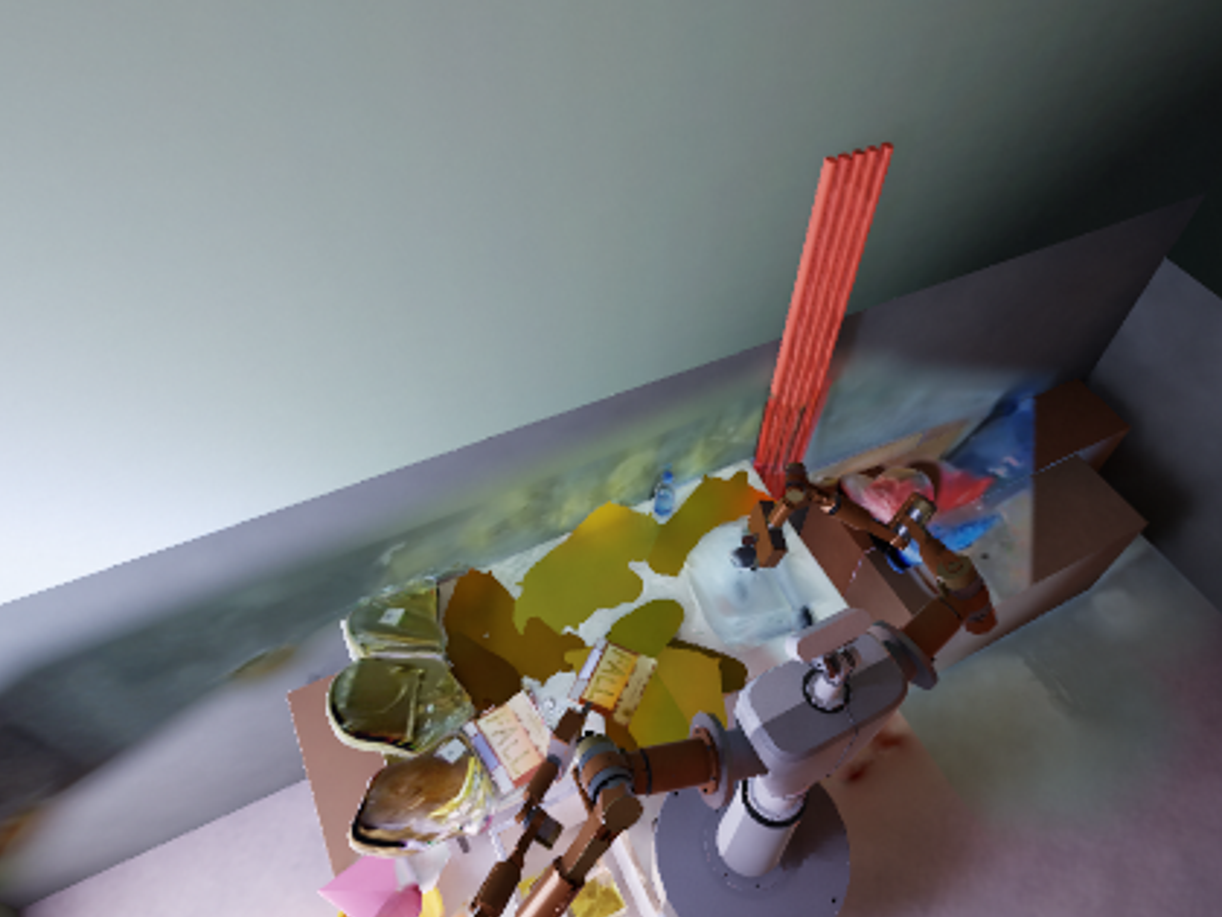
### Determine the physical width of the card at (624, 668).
Best guess: 0.15 m.

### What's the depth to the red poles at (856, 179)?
Maybe 1.85 m.

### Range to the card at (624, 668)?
Roughly 2.05 m.

